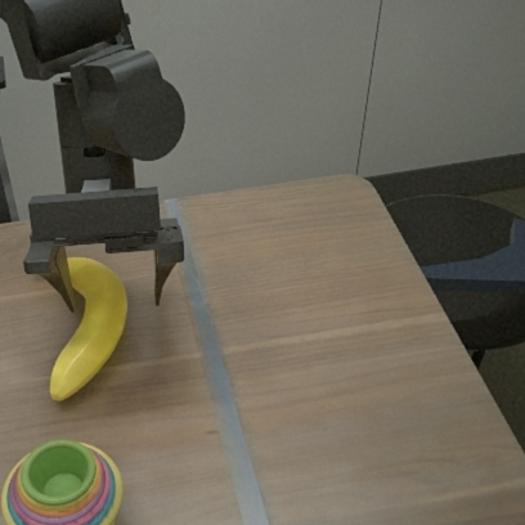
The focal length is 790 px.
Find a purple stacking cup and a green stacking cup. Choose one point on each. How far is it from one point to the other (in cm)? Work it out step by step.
Purple stacking cup: at (94, 503), depth ≈ 53.2 cm
Green stacking cup: at (41, 478), depth ≈ 55.4 cm
Offset in the image plane ≈ 4.1 cm
Depth offset = 55.4 - 53.2 = 2.2 cm
Straight-line distance = sqrt(offset in the image plane^2 + depth offset^2) = sqrt(4.1^2 + 2.2^2) = 4.7 cm
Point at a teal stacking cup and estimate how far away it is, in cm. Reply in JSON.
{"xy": [19, 521], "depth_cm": 53.7}
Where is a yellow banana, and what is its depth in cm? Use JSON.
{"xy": [79, 359], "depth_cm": 66.0}
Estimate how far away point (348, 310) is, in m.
0.73
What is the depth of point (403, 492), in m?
0.60
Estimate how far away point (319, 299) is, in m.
0.74
